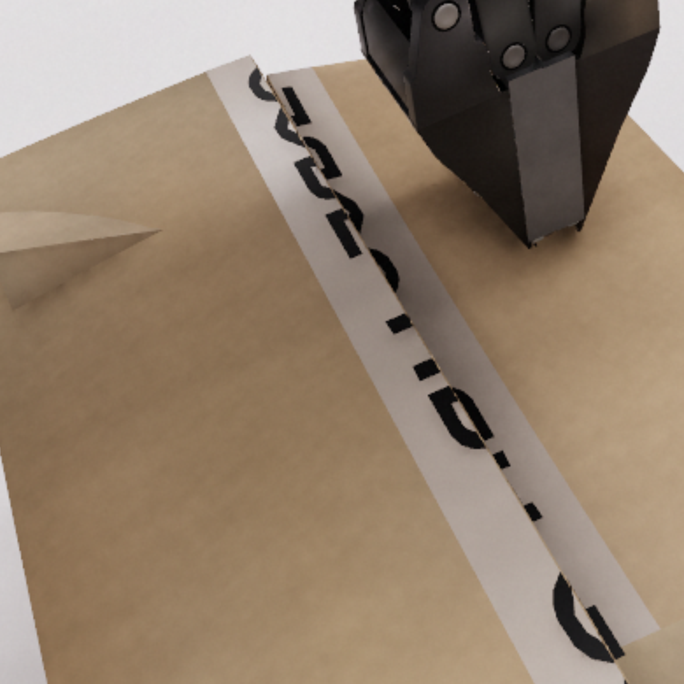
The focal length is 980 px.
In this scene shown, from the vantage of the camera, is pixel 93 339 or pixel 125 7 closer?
pixel 93 339

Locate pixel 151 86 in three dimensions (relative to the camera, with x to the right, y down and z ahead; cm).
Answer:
(-7.7, -10.4, 43.0)

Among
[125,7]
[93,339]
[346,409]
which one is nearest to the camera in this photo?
[346,409]

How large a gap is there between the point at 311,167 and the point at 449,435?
7.1cm

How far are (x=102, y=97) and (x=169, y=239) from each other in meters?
0.258

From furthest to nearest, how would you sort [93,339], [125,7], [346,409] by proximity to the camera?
[125,7] > [93,339] > [346,409]

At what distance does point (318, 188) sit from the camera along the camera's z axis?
0.189 metres

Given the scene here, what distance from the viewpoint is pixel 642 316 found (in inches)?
6.86

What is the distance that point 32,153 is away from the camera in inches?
8.68

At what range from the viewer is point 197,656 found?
0.133m

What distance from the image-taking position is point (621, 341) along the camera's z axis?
0.561ft

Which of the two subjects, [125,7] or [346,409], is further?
[125,7]

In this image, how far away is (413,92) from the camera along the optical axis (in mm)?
157

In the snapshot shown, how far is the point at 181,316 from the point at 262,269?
0.016 m

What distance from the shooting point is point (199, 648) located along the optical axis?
134mm

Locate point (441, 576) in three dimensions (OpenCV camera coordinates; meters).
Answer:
(0.013, 0.032, 0.131)

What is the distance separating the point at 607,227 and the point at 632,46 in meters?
0.038

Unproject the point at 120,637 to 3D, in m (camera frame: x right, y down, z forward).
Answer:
(-0.031, 0.041, 0.138)

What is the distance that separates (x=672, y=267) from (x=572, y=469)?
0.051m

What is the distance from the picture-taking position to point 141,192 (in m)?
0.202

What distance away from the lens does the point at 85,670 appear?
137 millimetres

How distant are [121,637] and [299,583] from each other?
26mm
